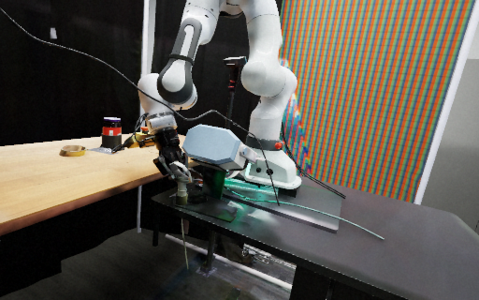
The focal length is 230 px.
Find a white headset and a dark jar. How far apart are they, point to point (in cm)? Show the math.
White headset: at (207, 146), depth ≈ 61.0 cm
Dark jar: at (108, 128), depth ≈ 100.6 cm
Difference in the image plane ≈ 48.2 cm
Depth difference = 100.6 − 61.0 = 39.6 cm
Total distance = √(difference in the image plane² + depth difference²) = √(48.2² + 39.6²) = 62.4 cm
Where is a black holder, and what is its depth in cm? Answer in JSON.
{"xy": [108, 141], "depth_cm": 101.4}
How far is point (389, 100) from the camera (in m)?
1.33
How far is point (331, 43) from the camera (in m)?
1.40
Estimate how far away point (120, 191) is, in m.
0.70
